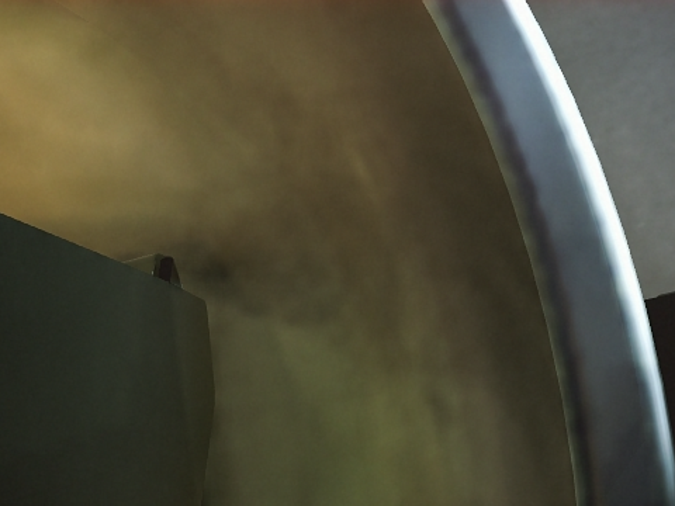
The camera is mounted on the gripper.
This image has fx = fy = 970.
**Question:** Find: distance between gripper tips and pixel (322, 478). Tell me briefly.
**Answer:** About 0.042 m straight-line.

**Question:** Find: distance between gripper tips and pixel (131, 68). Tell me briefly.
**Answer:** About 0.067 m straight-line.

**Question:** Find: distance between gripper tips and pixel (52, 0). Tell me briefly.
**Answer:** About 0.078 m straight-line.

